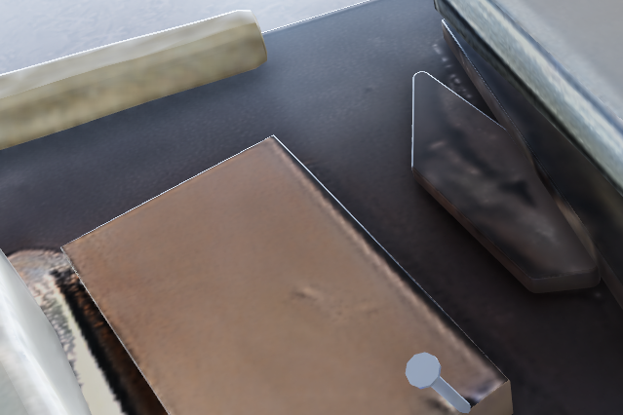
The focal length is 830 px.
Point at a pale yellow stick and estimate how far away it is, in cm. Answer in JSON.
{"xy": [33, 111], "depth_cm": 29.8}
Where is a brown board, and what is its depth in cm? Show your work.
Location: (242, 257)
Edges: (166, 412), (396, 261)
Size in the image = √((396 − 166)² + (412 − 261)²) = 275 px
Physical size ≈ 7.0 cm
Distance = focal length × physical size / size in the image = 830 × 7.0 / 275 = 21.1 cm
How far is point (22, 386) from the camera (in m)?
0.167
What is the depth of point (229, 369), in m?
0.205
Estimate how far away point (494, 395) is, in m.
0.188
